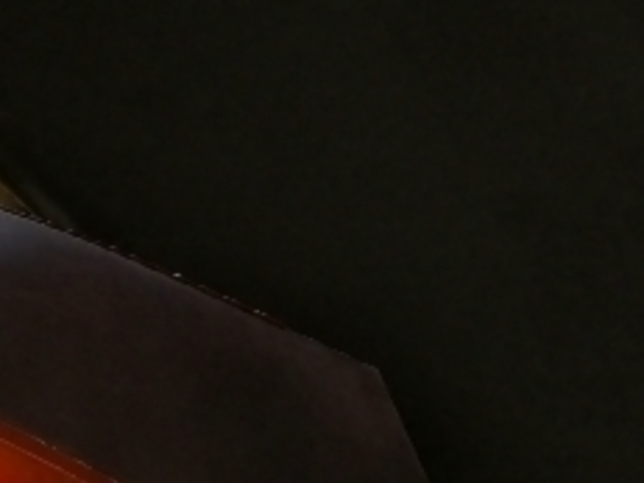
**Question:** distance from camera to the surface at (266,224)? Report lengths in centimeters.
**Answer:** 29.0

**Question:** Could you work out the distance between the surface at (274,199) and the surface at (313,448)? Report lengths in centimeters.
**Answer:** 4.3

**Question:** Between the surface at (232,392) and the surface at (352,196), which is nearer the lens?
**Answer:** surface at (232,392)

**Question:** Where along the depth axis is the surface at (313,448), counting from the camera? Report lengths in centimeters.
**Answer:** 25.4

**Question:** Now determine: the surface at (274,199) or the surface at (43,361), which is farther from the camera?
**Answer:** surface at (274,199)

